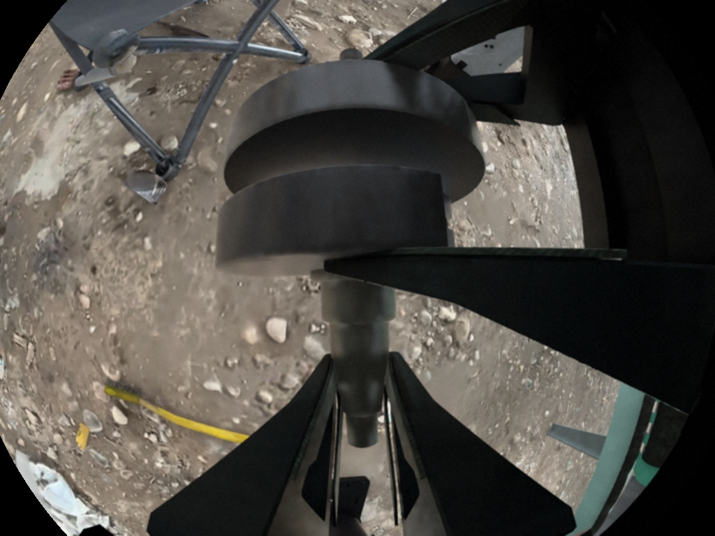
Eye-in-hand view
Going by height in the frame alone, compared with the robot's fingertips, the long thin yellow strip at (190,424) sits lower.
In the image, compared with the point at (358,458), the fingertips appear higher.
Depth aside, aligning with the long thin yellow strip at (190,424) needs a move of 7.4 inches to the left and 7.2 inches down.
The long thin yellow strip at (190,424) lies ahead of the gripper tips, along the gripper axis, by 2.2 inches.
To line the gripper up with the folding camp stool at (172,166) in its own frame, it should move 8.4 inches to the left and 2.8 inches up.
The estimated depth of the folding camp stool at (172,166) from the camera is 9.8 inches.
